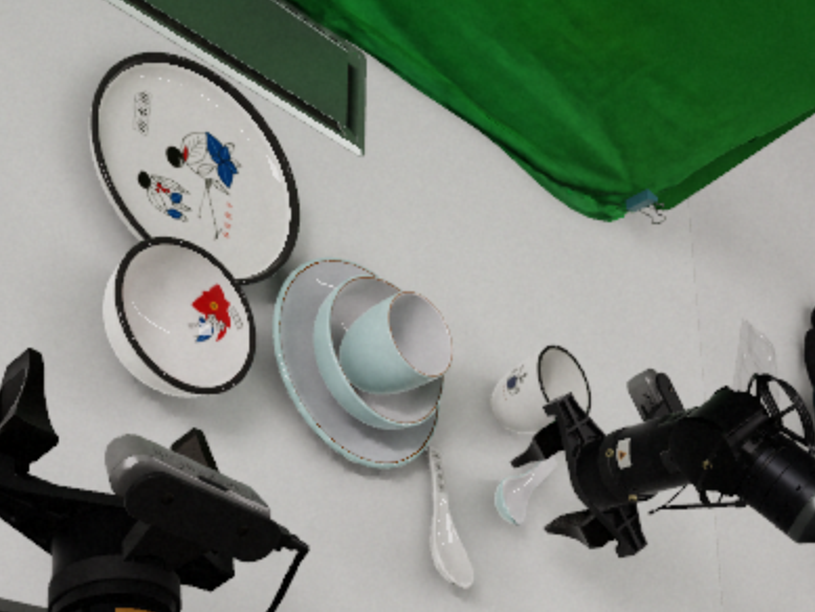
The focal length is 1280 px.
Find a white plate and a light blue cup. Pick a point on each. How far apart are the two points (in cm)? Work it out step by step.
White plate: at (174, 166), depth ≈ 95.7 cm
Light blue cup: at (417, 344), depth ≈ 104.7 cm
Offset across the image ≈ 21.5 cm
Depth offset = 104.7 − 95.7 = 9.0 cm
Distance = √(offset across the image² + depth offset²) = √(21.5² + 9.0²) = 23.3 cm
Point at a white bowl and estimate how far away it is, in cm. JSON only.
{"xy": [162, 334], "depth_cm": 90.5}
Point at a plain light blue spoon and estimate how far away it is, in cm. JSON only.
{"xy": [522, 487], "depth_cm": 117.9}
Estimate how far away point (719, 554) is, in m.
1.437
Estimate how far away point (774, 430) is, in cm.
91.6
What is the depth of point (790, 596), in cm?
154.0
